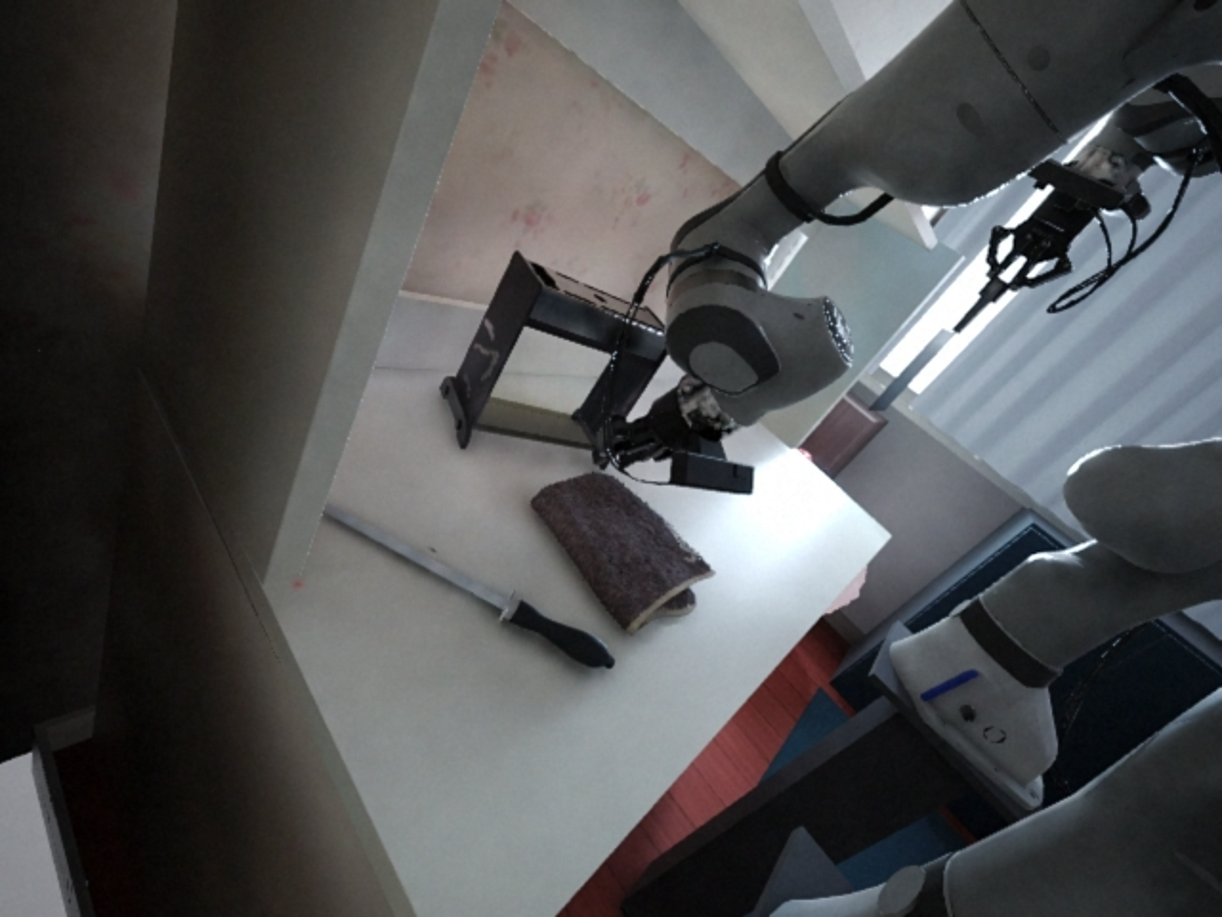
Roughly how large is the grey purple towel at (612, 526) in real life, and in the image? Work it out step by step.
Physical span ≈ 19.6 cm
Edge pixels: (575, 477), (680, 616)
Apparent span = sqrt((680 - 575)^2 + (616 - 477)^2) = 174 px
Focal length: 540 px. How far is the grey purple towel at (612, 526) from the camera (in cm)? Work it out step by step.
Depth = focal length * physical span / apparent span = 540 * 19.6 / 174 = 60.8 cm
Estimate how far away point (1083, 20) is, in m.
0.26
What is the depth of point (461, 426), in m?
0.63
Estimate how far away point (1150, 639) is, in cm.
145.4
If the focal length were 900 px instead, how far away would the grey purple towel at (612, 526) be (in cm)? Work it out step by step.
Depth = focal length * physical span / apparent span = 900 * 19.6 / 174 = 101.4 cm
